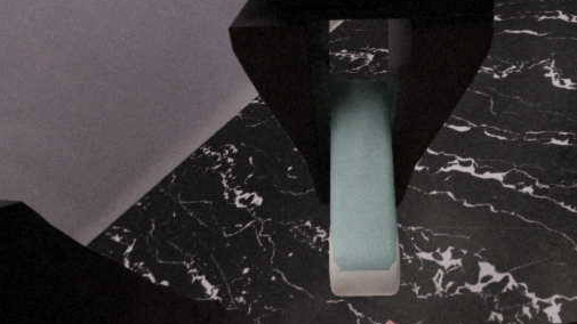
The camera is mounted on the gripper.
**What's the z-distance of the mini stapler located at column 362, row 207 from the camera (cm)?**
12.1 cm.

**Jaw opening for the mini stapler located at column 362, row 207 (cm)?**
2.0 cm.

